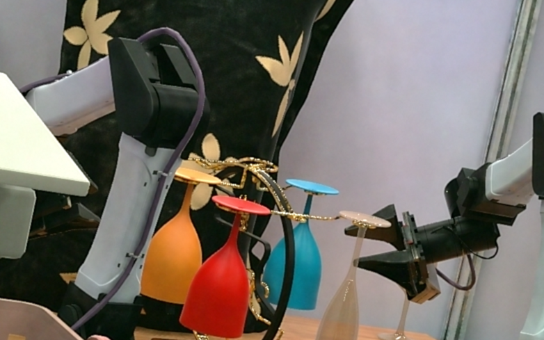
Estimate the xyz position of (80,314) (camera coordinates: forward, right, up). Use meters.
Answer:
(2.385, -0.222, -0.168)

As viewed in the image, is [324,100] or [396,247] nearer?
[396,247]

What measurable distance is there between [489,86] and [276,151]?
476 mm

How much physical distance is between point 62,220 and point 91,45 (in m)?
0.442

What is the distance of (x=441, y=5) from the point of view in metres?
3.392

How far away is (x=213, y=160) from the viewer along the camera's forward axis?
113.60 inches

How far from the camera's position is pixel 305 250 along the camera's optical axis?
2.813m

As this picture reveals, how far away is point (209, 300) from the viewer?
259.1 cm

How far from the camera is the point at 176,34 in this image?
7.744 feet

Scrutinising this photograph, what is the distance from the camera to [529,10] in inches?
134.29

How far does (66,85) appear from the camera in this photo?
8.073ft

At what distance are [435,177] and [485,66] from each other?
0.204 metres

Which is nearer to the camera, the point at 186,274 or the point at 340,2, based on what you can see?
the point at 186,274

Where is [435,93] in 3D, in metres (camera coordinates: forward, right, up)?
(3.419, 0.271, 0.127)

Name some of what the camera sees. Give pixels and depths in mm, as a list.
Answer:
- red wine glass [212, 299]: 2590 mm

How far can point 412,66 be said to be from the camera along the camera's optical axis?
3.393m

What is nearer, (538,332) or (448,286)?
(538,332)

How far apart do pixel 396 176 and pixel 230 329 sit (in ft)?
2.887
